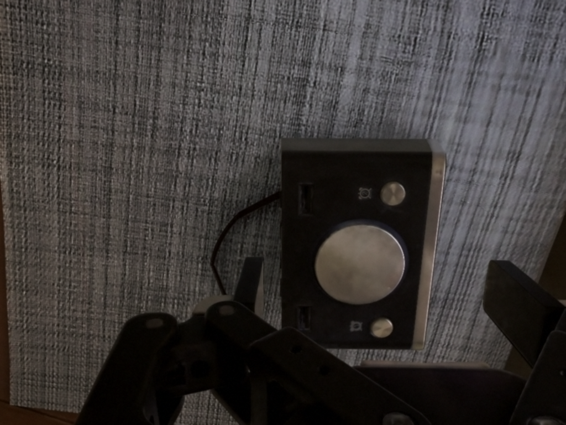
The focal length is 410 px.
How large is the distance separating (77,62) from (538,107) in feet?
0.829

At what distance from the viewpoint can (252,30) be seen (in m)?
0.216

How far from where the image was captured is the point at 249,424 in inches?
4.04

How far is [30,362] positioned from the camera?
0.914 feet

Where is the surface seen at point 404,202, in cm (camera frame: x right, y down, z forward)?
(5.2, -0.4, 17.4)

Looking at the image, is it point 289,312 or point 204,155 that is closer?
point 289,312

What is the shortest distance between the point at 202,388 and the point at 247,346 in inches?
1.00

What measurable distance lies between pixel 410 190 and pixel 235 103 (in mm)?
110

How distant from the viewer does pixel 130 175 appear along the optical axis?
0.789 ft

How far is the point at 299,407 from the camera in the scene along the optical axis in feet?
0.330

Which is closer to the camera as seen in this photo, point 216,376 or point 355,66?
point 216,376

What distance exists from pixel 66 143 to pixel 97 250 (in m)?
0.068

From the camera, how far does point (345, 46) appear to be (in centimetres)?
21.7

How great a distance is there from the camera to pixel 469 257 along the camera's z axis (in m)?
0.249

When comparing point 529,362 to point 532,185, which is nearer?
point 529,362

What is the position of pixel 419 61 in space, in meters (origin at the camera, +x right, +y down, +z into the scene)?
(0.073, -0.080, 0.217)

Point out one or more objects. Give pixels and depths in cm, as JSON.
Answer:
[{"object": "black box", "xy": [360, 274], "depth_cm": 18.1}, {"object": "power cord", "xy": [266, 201], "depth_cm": 23.6}]

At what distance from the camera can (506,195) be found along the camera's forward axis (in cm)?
23.6
